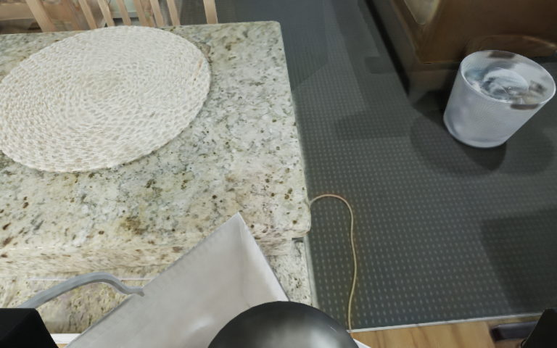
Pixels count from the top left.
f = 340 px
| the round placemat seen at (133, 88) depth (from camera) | 2 feet |
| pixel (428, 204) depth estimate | 5 feet |
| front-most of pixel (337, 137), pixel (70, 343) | pixel (70, 343) |
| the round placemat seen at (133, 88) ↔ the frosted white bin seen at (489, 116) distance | 5 feet |
